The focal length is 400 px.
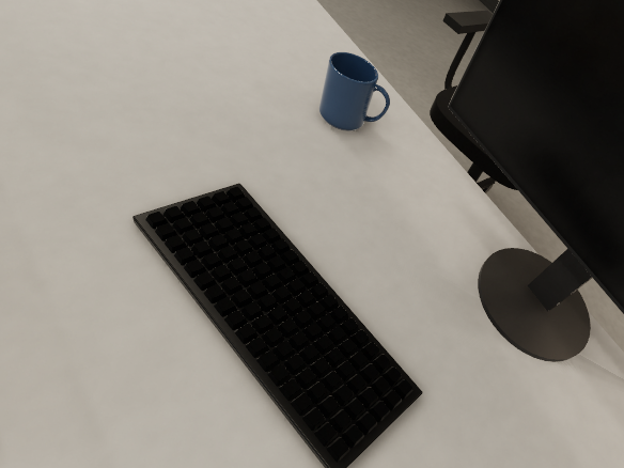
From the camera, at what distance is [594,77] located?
0.372 meters

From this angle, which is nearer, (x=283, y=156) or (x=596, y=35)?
(x=596, y=35)

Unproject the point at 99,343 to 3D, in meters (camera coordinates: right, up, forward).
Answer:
(-0.179, -0.109, 0.436)

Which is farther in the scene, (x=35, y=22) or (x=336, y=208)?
(x=35, y=22)

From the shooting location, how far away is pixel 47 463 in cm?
37.0

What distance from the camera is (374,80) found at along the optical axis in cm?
65.5

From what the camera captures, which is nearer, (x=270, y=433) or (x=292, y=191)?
(x=270, y=433)

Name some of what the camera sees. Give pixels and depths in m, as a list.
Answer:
- keyboard (348, 365): 0.423 m
- mug (342, 106): 0.678 m

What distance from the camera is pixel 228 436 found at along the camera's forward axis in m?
0.389

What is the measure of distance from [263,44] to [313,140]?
25.9 cm

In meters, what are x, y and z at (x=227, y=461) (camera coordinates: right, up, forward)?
(-0.065, -0.209, 0.375)

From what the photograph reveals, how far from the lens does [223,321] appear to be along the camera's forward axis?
451mm

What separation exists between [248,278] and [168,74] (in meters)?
0.394

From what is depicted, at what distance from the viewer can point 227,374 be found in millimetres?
426

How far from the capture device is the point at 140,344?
439 mm

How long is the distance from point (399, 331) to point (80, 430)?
31.4 centimetres

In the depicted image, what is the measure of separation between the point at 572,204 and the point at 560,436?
29.4cm

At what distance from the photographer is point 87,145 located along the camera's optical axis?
23.41 inches
